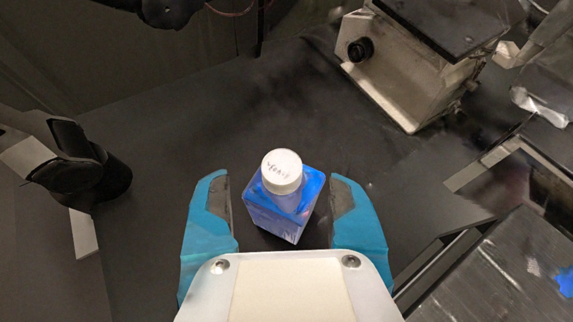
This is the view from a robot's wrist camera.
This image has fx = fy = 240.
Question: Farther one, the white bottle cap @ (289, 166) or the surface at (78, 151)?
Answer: The surface at (78, 151).

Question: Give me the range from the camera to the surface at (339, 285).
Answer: Roughly 5.2 centimeters.

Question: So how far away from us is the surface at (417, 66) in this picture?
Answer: Roughly 39.9 centimeters.

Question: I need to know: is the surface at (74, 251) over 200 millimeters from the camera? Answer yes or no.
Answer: Yes.

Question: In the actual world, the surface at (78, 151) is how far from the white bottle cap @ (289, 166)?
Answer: Roughly 28.6 centimeters.

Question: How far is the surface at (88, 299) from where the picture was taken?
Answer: Roughly 36.7 centimeters.

